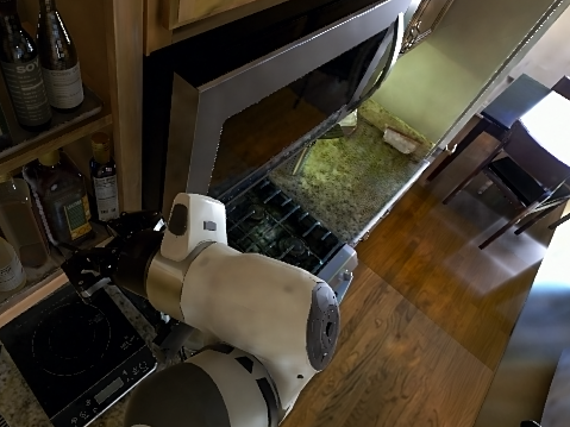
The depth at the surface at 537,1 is 1.493 m.
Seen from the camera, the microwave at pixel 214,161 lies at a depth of 0.663 m.
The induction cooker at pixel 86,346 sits 1.058 m from the camera.
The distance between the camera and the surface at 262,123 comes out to 0.715 m.
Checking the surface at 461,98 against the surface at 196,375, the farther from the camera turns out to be the surface at 461,98.
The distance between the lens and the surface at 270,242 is 1.551 m.
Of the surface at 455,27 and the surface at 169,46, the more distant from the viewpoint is the surface at 455,27.
